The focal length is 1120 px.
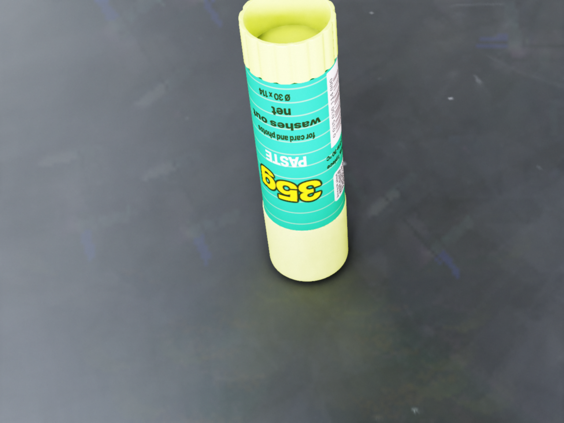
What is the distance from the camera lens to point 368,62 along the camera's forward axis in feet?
1.649

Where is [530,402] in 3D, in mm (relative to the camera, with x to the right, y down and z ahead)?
(84, 64, 377)

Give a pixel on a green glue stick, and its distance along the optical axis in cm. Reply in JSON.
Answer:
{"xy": [288, 137], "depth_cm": 36.4}

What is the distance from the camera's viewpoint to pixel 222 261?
430 mm

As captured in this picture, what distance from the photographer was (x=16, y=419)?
1.275 ft

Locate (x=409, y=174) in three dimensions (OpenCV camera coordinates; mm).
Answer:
(51, -15, 454)

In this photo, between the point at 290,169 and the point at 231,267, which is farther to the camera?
the point at 231,267

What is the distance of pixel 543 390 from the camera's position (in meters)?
0.380

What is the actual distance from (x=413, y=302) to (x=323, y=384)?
0.048 metres

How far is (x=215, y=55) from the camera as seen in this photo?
514mm

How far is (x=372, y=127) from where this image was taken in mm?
474

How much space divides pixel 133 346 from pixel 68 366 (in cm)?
2.4

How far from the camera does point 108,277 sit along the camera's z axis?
0.429 meters

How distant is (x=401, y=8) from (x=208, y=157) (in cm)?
12.8

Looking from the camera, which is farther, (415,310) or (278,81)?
(415,310)

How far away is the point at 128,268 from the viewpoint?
0.431 metres

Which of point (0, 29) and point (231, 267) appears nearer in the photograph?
point (231, 267)

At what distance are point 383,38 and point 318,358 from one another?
180 millimetres
